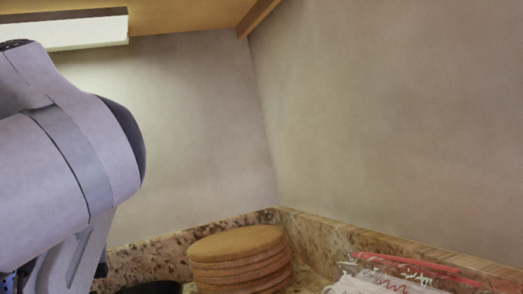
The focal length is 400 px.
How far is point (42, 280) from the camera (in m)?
0.340
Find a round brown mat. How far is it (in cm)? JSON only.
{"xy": [252, 243], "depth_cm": 66.9}
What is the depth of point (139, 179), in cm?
30.5
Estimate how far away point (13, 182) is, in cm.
24.0
